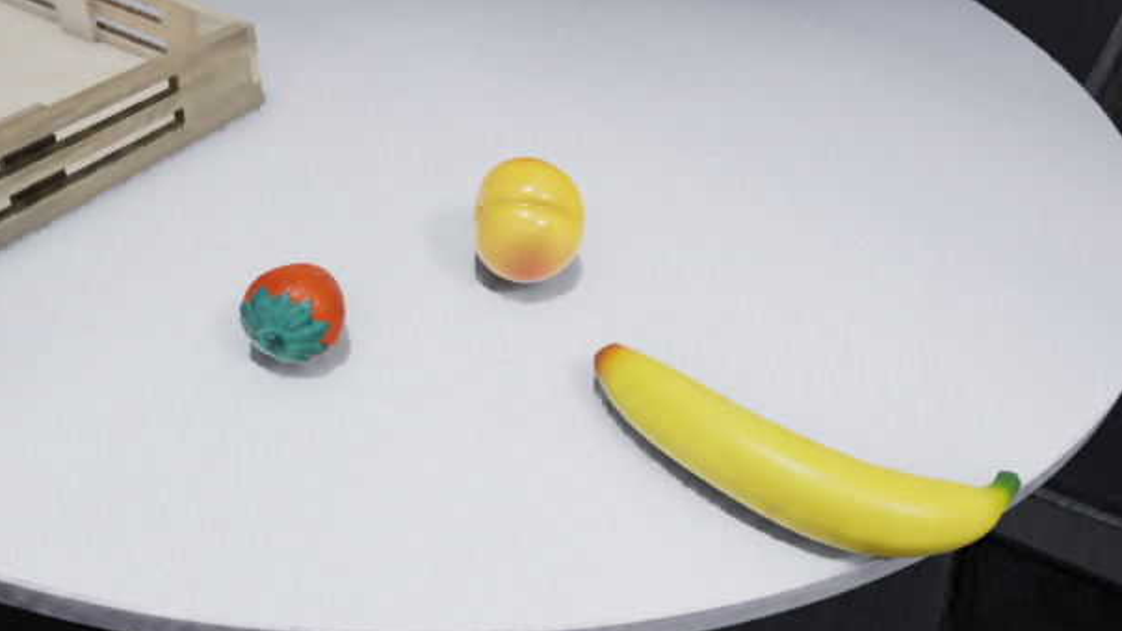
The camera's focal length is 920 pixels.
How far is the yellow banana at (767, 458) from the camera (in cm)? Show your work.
Physical span ≈ 15.1 cm
Opposite edges: (617, 409), (988, 530)
Span in pixels = √((988 - 617)² + (530 - 409)²) = 390 px
Distance from the camera = focal length · physical span / span in pixels = 920 · 15.1 / 390 = 35.6 cm
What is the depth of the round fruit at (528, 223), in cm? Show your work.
Physical span ≈ 6.0 cm
Opposite edges: (528, 157), (528, 282)
Span in pixels = 282 - 157 = 125 px
Distance from the camera = focal length · physical span / span in pixels = 920 · 6.0 / 125 = 44.2 cm
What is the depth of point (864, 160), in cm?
60.4
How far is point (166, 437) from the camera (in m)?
0.373
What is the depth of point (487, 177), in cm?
44.6
